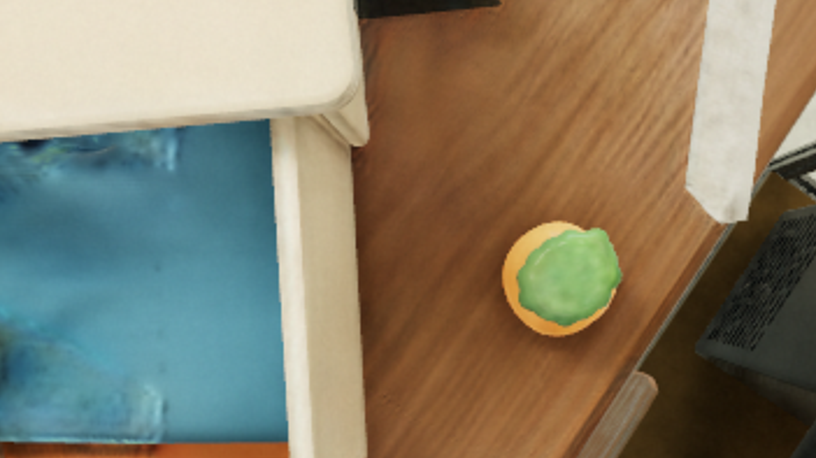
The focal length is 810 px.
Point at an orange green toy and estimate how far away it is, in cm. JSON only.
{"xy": [545, 263], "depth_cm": 24.0}
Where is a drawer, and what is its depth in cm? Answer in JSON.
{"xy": [321, 428], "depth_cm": 20.9}
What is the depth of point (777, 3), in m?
0.280
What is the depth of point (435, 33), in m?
0.276
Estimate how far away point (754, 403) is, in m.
0.791
